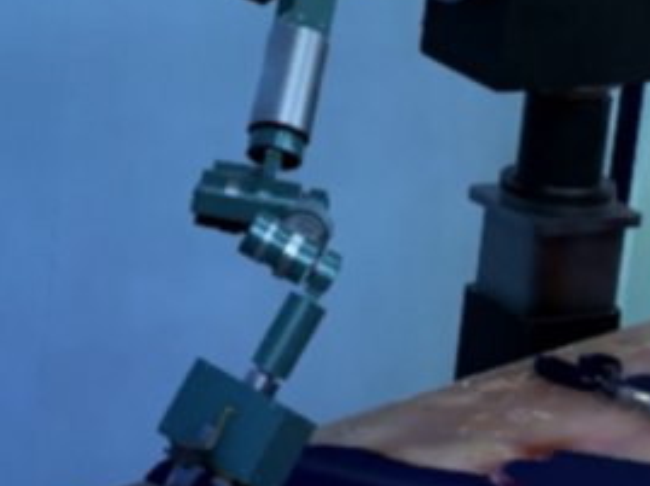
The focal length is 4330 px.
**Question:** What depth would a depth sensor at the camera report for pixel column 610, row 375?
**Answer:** 474 cm

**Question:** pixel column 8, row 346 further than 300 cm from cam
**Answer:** yep

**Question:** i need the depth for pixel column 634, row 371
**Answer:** 480 cm

